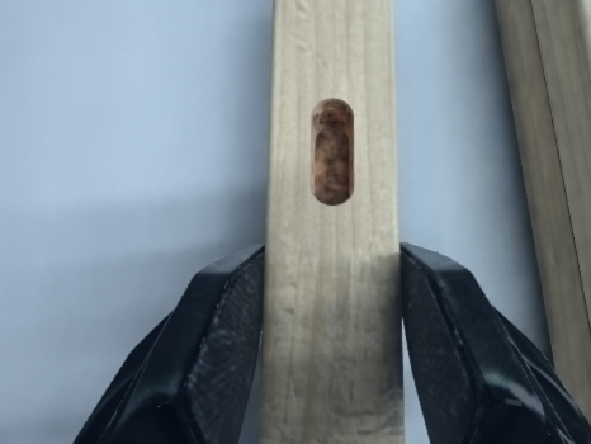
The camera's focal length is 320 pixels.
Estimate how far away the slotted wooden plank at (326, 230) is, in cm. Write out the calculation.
Actual size: about 3.4 cm
Edge pixels: (265, 230), (399, 230)
Apparent size = 399 - 265 = 134 px
Distance from the camera = focal length * actual size / apparent size = 320 * 3.4 / 134 = 8.1 cm
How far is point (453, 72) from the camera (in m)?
0.130
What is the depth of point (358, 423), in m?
0.074
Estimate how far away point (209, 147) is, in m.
0.129
